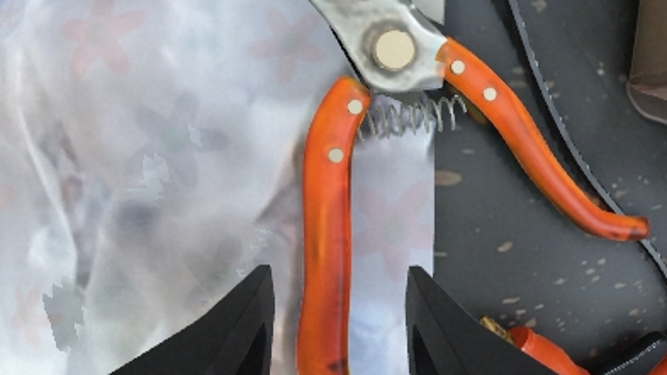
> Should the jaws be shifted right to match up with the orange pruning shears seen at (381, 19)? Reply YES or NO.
YES
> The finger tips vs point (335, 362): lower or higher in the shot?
higher
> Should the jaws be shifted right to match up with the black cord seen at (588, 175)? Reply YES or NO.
YES
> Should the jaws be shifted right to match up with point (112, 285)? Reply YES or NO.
NO
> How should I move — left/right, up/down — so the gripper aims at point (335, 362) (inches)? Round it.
left 0; down 2
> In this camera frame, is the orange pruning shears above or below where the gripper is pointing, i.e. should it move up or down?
up
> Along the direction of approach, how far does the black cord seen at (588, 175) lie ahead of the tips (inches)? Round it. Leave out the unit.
3
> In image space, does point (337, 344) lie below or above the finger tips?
below
